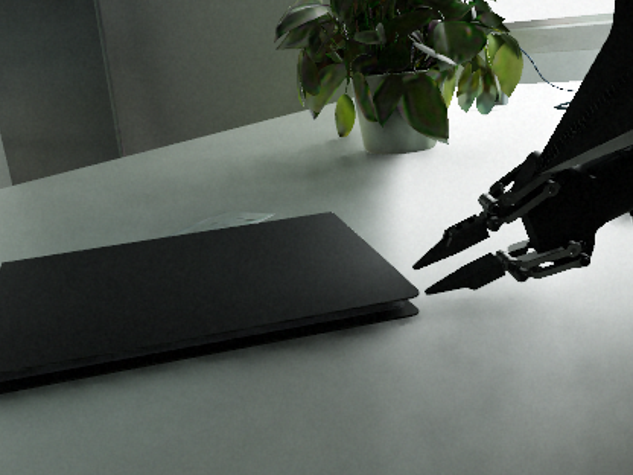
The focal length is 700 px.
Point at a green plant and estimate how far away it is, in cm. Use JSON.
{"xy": [382, 38], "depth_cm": 106.1}
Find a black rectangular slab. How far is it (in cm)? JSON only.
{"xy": [15, 338], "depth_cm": 50.3}
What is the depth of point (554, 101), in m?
1.607
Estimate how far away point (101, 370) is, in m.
0.480
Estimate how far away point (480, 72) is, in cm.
116.4
